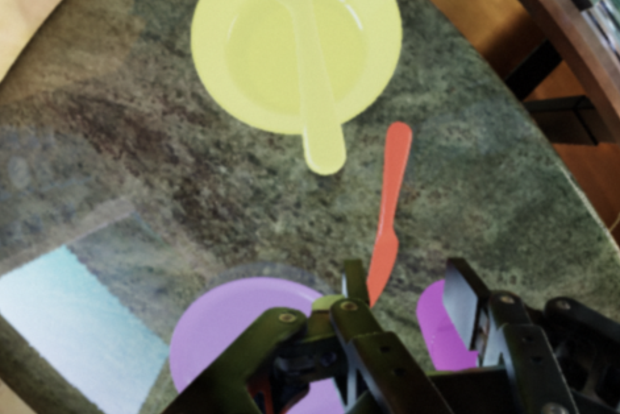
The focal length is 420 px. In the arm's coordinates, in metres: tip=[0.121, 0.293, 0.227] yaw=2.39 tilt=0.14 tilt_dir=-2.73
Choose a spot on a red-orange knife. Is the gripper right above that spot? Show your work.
Red-orange knife: at (398, 160)
Going straight down, the gripper lands at: (345, 205)
Offset right in the image ≈ 0.045 m
Offset up in the image ≈ 0.040 m
Image right, in the arm's axes = (cos(yaw), sin(yaw)) = (cos(2.39), sin(2.39)) = (-0.731, 0.683)
Image up, in the arm's axes = (-sin(yaw), cos(yaw)) = (-0.683, -0.731)
Move = offset right × image right + offset up × image up = 0.045 × (-0.731, 0.683) + 0.040 × (-0.683, -0.731) = (-0.060, 0.001) m
Goal = tip + move = (0.121, 0.293) + (-0.060, 0.001) = (0.061, 0.294) m
Distance to move = √((-0.060)² + 0.001²) = 0.060 m
Lined up (within 0.02 m)? 0.060 ≥ 0.02, so no
